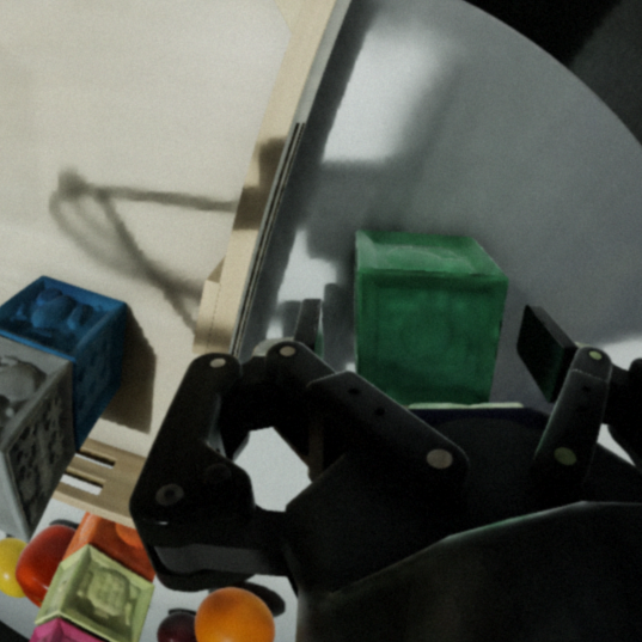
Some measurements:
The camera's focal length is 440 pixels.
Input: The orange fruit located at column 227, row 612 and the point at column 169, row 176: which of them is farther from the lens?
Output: orange fruit located at column 227, row 612
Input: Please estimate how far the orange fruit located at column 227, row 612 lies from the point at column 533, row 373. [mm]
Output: 284
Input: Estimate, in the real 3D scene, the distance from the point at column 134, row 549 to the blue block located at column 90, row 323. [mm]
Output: 163
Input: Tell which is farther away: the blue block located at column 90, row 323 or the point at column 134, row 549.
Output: point at column 134, row 549
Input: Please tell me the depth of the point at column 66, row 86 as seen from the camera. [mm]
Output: 155
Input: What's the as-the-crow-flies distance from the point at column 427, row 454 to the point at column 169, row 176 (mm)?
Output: 157
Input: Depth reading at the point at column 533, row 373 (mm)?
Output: 144
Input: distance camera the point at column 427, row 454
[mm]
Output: 74
